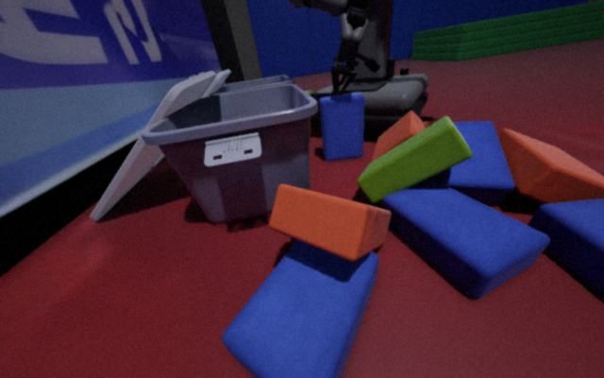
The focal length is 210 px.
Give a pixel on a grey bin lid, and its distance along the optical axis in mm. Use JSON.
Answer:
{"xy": [139, 146], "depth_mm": 541}

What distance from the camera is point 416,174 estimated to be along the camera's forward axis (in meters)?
0.448

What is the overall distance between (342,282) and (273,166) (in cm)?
29.2

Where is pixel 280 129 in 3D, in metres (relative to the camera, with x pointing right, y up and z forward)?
(-0.045, 0.124, 0.436)

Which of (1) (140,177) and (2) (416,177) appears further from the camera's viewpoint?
(1) (140,177)

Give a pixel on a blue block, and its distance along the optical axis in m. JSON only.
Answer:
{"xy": [338, 138], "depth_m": 0.757}

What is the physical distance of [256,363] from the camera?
0.793 ft

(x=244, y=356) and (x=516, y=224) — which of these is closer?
(x=244, y=356)

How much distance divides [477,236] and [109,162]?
1214mm

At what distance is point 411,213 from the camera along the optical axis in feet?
1.345

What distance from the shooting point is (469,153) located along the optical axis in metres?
0.390

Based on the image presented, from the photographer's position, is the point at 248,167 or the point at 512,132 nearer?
the point at 248,167

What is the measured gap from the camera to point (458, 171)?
1.627ft

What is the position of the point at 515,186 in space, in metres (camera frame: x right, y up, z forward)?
(0.465, 0.005, 0.450)

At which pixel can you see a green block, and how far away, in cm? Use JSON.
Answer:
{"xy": [444, 142], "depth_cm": 40.0}

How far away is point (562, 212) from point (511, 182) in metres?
0.105

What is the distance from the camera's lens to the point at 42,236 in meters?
0.616

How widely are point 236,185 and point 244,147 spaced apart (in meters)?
0.137

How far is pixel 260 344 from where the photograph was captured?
0.256 m

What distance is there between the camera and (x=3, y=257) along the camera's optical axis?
20.68 inches
